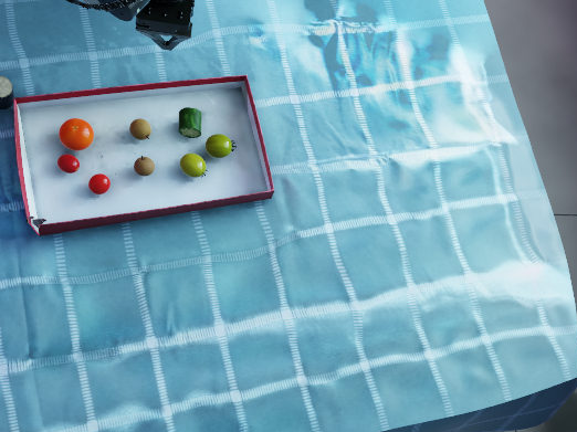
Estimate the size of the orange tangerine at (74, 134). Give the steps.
True size ≈ 4.4 cm
Edge pixels: (58, 134), (93, 134)
Size in pixels = 93 − 58 = 35 px
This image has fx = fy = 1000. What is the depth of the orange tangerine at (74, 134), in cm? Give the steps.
Distance from the camera = focal length × true size ÷ size in pixels = 1000 × 4.4 ÷ 35 = 125.7 cm
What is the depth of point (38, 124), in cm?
133.2
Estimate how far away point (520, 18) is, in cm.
234.6
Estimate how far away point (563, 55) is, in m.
2.34
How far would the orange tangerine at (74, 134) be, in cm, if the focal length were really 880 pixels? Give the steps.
Distance from the camera = focal length × true size ÷ size in pixels = 880 × 4.4 ÷ 35 = 110.6 cm
